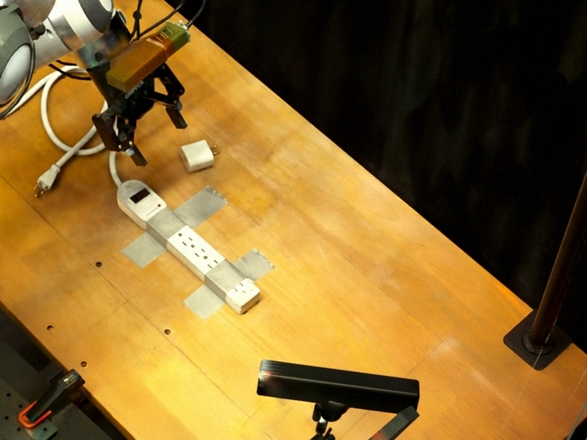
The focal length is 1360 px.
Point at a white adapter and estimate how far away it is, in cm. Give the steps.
Pixel: (192, 158)
Edge pixels: (196, 142), (204, 167)
Apparent size = √((204 − 196)² + (167 − 142)²) = 26 px
Actual size ≈ 4.4 cm
Distance from the camera = focal length × actual size ÷ apparent size = 1360 × 4.4 ÷ 26 = 230.2 cm
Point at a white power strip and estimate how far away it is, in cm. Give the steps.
Pixel: (183, 243)
Edge pixels: (174, 234), (212, 268)
Apparent size = √((212 − 174)² + (268 − 234)²) = 51 px
Actual size ≈ 8.3 cm
Distance from the camera = focal length × actual size ÷ apparent size = 1360 × 8.3 ÷ 51 = 221.3 cm
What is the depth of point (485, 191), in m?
2.110
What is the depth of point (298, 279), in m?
2.109
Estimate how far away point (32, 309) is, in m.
2.039
